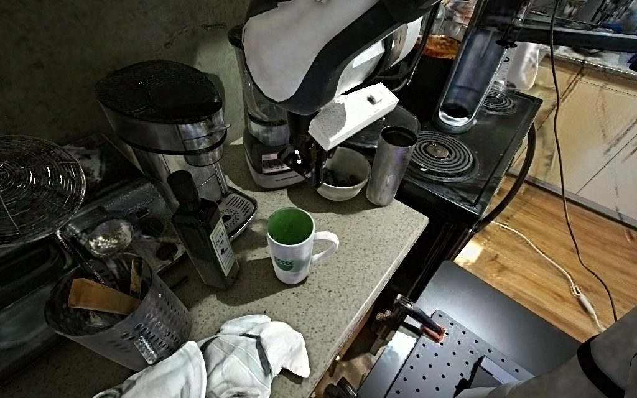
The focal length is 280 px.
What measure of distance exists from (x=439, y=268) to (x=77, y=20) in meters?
0.866

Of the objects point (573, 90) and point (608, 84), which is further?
point (573, 90)

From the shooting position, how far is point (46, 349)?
1.497 ft

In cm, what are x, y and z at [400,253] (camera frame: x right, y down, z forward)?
(18.3, 12.2, 63.6)

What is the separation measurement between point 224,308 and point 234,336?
3.89 inches

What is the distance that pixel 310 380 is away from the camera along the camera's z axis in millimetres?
463

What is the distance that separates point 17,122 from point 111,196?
22.7cm

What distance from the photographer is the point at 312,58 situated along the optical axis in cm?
20.0

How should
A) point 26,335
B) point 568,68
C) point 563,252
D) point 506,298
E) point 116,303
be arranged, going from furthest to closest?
point 563,252 > point 568,68 > point 506,298 > point 26,335 > point 116,303

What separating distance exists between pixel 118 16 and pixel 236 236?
18.42 inches

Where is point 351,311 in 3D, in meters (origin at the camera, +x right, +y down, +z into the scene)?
(0.062, 0.214, 0.543)

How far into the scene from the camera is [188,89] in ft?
1.492

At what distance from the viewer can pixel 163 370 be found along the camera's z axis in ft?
1.403

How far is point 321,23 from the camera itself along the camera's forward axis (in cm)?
18.2

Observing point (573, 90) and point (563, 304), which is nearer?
point (563, 304)

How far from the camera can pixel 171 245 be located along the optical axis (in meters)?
0.522

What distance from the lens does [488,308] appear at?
0.624 m
